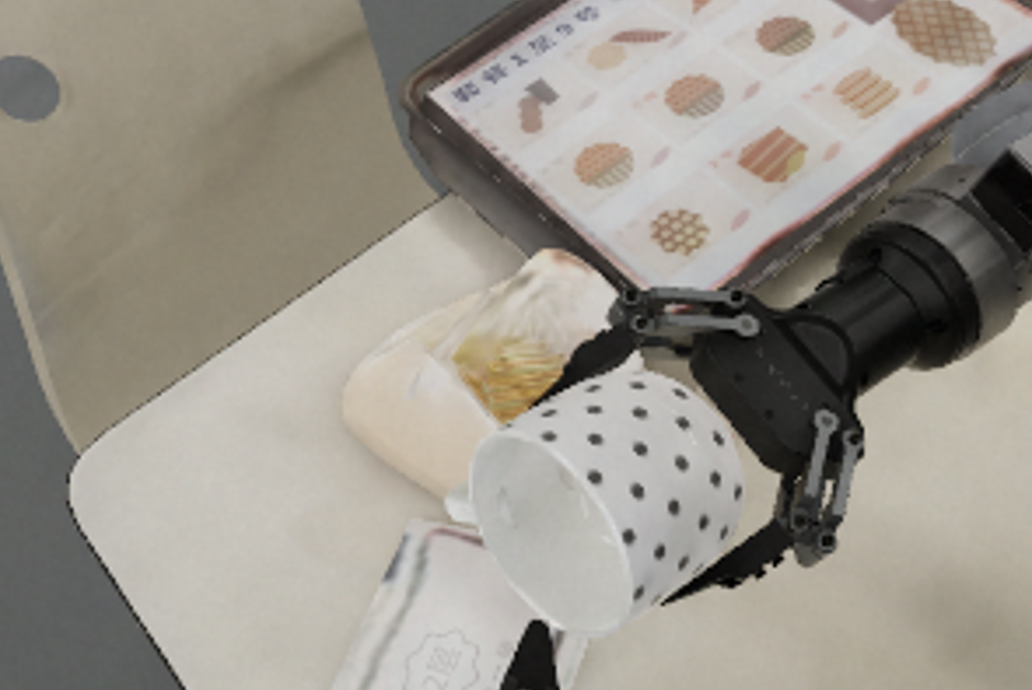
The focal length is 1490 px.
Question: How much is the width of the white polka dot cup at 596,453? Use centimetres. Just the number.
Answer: 11.3

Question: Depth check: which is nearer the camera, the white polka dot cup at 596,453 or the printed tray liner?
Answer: white polka dot cup

